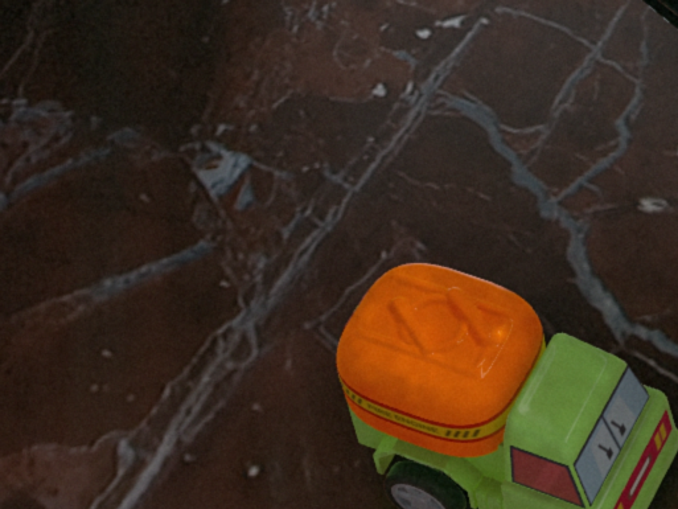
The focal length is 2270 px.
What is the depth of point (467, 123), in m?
0.411
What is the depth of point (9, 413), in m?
0.386
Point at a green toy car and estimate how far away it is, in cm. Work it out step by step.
Location: (481, 377)
Edges: (339, 341), (650, 502)
Size in pixels = √((650 − 339)² + (502 − 341)²) = 350 px
Real size ≈ 5.5 cm
Distance from the camera = focal length × real size ÷ size in pixels = 2270 × 5.5 ÷ 350 = 35.7 cm
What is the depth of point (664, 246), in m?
0.390
